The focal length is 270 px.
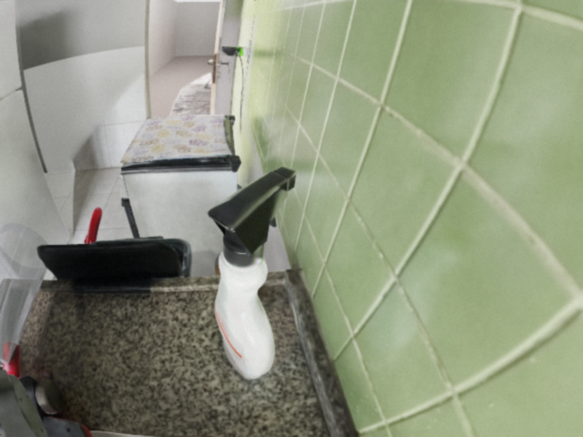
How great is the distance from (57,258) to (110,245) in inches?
4.36

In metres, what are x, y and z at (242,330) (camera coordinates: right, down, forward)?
(-0.047, 0.108, 0.244)

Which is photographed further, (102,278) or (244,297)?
(102,278)

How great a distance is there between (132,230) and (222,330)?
0.948m

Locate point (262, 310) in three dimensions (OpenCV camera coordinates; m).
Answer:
(-0.029, 0.092, 0.259)

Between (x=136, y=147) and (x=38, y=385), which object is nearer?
(x=38, y=385)

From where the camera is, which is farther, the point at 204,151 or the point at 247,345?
the point at 204,151

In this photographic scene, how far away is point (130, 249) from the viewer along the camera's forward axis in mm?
339

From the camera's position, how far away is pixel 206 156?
2.981 feet

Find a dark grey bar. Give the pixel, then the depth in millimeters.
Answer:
(124,203), 917 millimeters

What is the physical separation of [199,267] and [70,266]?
930 millimetres

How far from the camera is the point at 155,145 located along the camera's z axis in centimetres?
92.6

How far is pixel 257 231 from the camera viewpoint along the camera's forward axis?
7.65 inches

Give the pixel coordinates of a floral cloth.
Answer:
(164,145)

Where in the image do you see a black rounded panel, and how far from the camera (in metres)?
(98, 259), 0.337 metres

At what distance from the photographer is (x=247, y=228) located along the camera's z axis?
180 millimetres

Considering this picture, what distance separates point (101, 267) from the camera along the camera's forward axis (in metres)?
0.354

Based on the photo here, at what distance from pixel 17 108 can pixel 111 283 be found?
1380 mm

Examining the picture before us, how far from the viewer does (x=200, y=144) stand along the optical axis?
967 millimetres

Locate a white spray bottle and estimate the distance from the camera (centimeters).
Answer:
(240, 324), 24.4 centimeters

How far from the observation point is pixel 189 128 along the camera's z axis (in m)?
1.064
